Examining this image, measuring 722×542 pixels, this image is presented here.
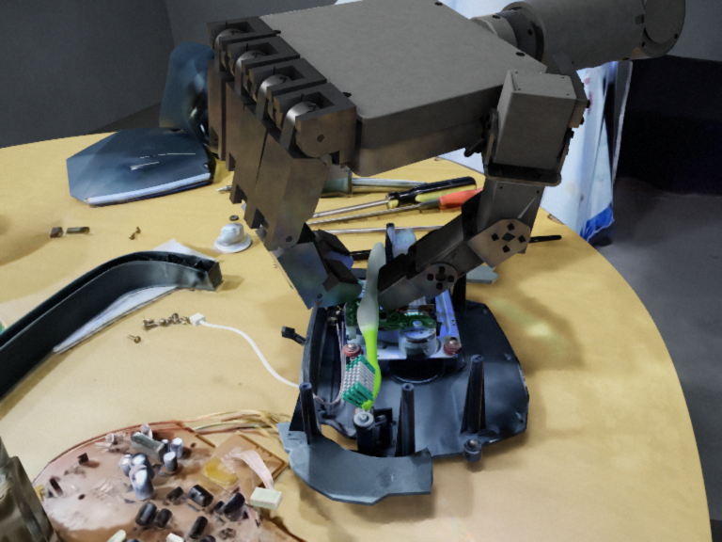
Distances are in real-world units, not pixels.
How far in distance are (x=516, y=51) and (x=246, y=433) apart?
26.6 cm

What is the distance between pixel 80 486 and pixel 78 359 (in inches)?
4.77

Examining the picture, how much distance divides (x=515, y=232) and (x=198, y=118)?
1.708ft

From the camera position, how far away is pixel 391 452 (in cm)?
31.9

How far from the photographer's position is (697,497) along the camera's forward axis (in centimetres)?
29.3

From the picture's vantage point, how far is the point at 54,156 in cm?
78.1

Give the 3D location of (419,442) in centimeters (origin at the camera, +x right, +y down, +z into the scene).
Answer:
(3.2, 9.3, 32.3)

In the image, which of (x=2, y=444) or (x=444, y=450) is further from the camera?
(x=444, y=450)

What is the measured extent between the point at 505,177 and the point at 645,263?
1.879 meters

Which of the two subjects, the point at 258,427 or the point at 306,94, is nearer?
the point at 306,94

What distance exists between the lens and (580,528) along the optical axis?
282mm

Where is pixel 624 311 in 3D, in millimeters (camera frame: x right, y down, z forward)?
(188, 29, 425)

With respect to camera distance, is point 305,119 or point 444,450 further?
point 444,450

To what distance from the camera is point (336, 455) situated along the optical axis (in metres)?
0.294

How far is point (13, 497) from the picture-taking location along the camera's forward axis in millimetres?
260

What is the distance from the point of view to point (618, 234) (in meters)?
2.137

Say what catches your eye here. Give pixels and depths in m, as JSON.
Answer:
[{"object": "black carry handle", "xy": [39, 331], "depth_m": 0.410}, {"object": "white sheet", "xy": [110, 311], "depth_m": 0.458}, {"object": "silver knob", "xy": [226, 242], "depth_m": 0.533}, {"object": "dark angular slab", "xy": [151, 150], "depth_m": 0.706}]

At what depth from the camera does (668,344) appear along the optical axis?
1607 millimetres
